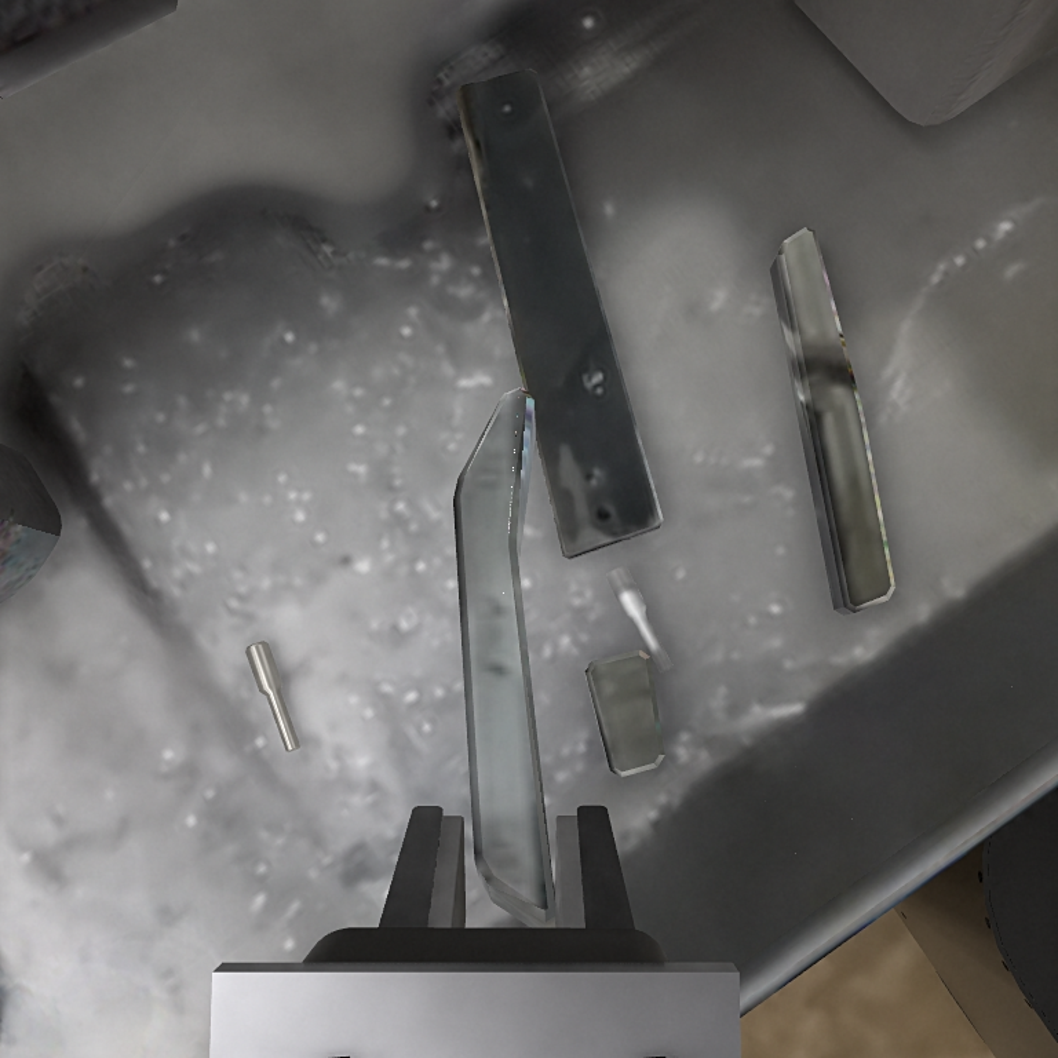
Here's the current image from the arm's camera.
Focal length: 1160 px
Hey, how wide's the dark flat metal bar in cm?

2.5

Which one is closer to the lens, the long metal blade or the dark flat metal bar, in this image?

long metal blade

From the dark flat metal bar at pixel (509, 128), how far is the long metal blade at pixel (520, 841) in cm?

20.7

